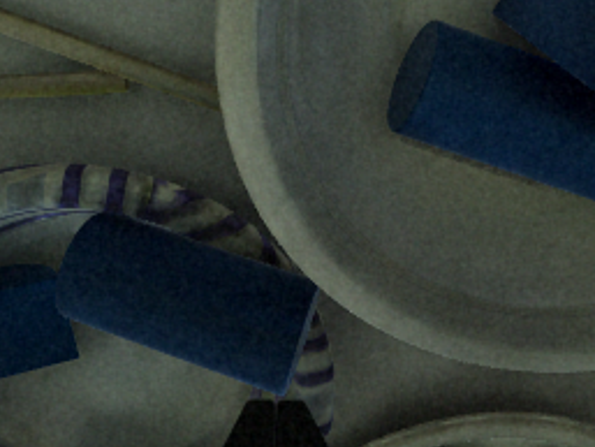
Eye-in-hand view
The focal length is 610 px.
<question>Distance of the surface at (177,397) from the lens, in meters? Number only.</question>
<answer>0.224</answer>
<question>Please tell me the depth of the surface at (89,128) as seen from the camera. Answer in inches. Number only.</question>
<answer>7.1</answer>
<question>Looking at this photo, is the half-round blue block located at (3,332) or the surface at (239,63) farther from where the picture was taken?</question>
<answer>half-round blue block located at (3,332)</answer>
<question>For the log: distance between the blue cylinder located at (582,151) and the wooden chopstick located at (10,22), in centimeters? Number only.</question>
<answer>14.9</answer>
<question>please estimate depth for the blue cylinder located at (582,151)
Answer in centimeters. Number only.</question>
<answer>14.7</answer>
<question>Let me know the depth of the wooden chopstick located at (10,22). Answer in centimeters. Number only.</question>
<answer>15.7</answer>
